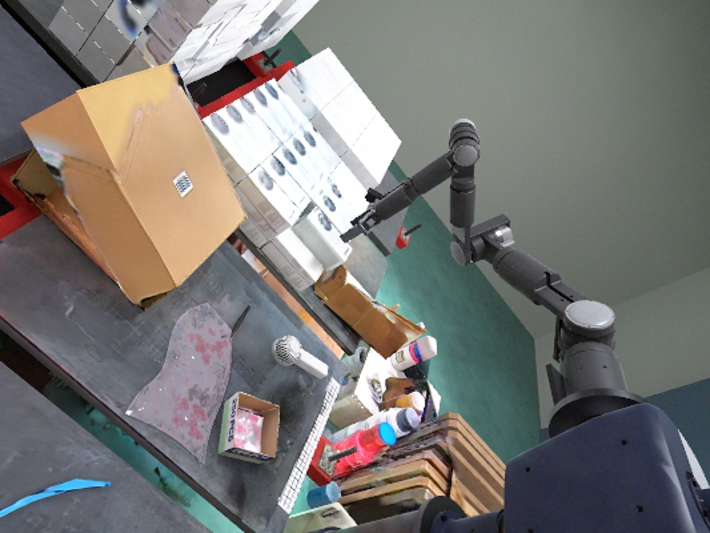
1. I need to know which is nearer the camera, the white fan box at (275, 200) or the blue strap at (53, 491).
the blue strap
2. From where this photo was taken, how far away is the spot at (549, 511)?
670 mm
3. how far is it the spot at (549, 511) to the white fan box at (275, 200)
782 mm
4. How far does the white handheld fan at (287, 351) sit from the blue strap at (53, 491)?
481 mm
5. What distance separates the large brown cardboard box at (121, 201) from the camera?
741 mm
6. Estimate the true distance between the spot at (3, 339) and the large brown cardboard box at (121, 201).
1019 mm
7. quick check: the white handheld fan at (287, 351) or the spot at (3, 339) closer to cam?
the white handheld fan at (287, 351)
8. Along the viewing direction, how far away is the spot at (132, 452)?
1567 mm
